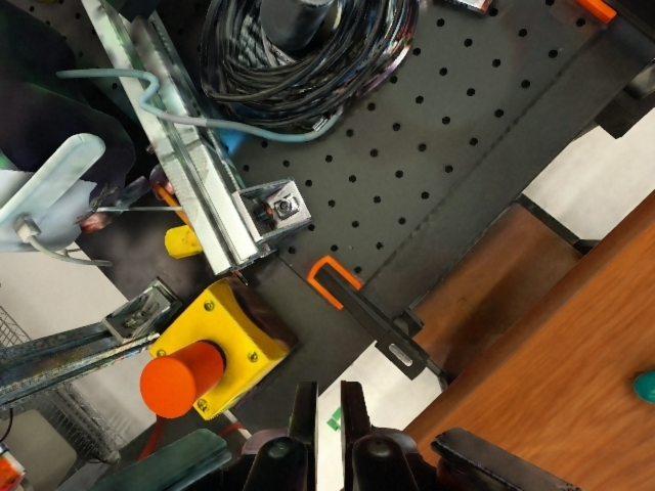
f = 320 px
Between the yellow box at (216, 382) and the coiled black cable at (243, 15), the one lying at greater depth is the coiled black cable.
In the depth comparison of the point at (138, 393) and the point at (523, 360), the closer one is the point at (523, 360).
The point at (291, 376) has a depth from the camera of 28 cm.
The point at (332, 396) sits 104 cm from the camera.
